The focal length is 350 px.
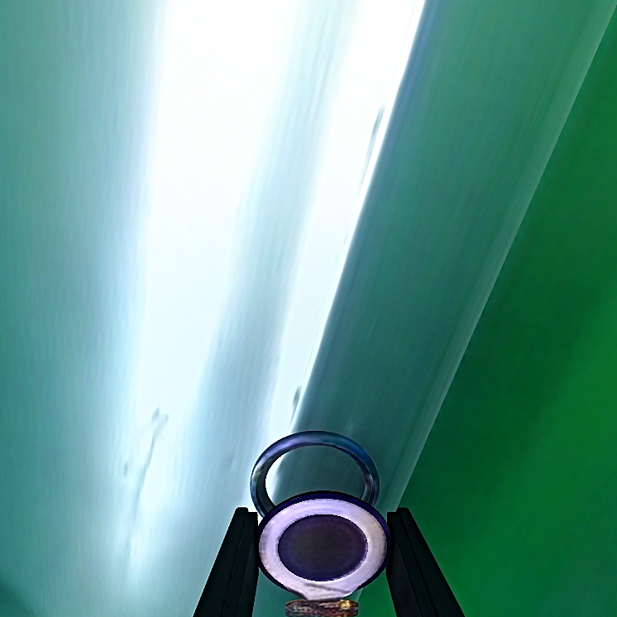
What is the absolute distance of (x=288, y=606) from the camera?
0.393 ft

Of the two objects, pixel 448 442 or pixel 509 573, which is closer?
pixel 448 442

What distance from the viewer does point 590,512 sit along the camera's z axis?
161mm

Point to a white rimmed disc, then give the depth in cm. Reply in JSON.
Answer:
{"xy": [350, 538], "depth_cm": 10.9}

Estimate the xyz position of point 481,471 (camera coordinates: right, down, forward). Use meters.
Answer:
(0.076, 0.072, 0.154)

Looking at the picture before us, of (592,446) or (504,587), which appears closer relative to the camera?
(592,446)

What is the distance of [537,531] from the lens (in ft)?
0.541

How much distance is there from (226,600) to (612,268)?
6.28 inches

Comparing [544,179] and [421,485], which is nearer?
[544,179]

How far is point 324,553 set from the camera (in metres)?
0.110

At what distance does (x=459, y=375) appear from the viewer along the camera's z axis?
0.139m

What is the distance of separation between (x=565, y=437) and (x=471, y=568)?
82mm

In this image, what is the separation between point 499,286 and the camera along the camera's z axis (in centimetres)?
12.8

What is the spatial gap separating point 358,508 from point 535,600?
0.154 m

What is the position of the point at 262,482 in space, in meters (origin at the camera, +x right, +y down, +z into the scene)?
(-0.018, 0.066, 0.133)

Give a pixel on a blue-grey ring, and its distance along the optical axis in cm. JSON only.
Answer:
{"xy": [273, 452], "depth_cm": 12.6}

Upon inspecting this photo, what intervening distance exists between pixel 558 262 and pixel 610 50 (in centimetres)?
6.5

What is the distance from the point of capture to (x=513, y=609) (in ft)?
0.596

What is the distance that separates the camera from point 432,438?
148mm
